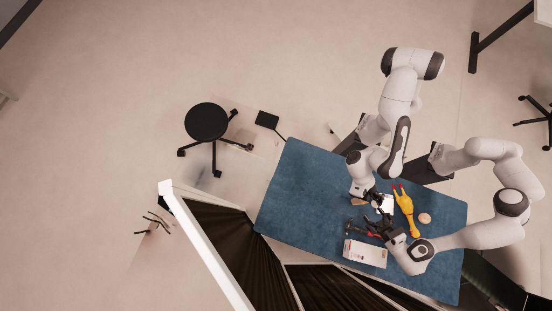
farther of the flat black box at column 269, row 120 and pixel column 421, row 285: the flat black box at column 269, row 120
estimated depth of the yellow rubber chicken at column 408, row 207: 1.34 metres
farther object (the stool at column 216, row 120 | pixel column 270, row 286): the stool at column 216, row 120
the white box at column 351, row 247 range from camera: 1.22 metres
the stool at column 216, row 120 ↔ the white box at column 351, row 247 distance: 1.25 metres
